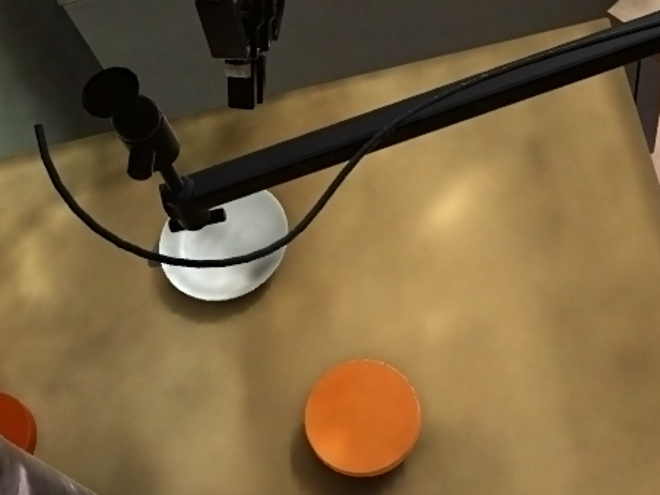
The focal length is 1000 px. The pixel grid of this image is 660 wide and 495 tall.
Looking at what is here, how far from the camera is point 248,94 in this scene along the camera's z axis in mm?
750

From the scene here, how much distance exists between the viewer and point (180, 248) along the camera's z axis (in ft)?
2.552

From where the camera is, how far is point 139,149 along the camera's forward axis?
465mm

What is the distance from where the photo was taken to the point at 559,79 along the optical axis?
0.519 m

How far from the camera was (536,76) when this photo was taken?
0.514 meters

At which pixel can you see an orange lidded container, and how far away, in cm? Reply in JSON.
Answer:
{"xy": [381, 425], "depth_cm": 66.4}

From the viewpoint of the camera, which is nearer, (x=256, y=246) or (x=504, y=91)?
(x=504, y=91)

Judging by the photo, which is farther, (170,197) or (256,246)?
(256,246)

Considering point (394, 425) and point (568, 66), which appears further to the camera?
point (394, 425)

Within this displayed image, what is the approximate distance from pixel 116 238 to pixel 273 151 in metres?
0.117

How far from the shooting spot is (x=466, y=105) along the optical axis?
1.695ft

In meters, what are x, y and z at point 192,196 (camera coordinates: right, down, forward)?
(-0.072, -0.027, 0.521)

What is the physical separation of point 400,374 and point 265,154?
0.219 meters

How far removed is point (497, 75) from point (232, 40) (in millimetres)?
246

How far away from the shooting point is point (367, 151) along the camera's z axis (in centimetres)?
51.4

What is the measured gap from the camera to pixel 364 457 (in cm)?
65.6

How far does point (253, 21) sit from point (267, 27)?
0.031 metres

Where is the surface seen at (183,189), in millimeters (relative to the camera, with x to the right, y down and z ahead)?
(-77, -31, 519)
